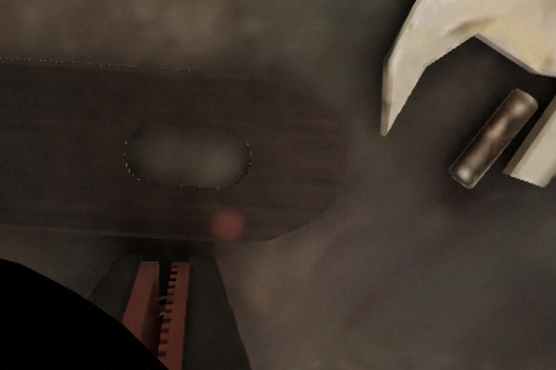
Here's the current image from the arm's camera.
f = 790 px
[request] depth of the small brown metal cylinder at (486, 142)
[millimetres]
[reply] ~136 mm
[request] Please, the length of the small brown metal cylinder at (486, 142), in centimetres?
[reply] ~1.9 cm
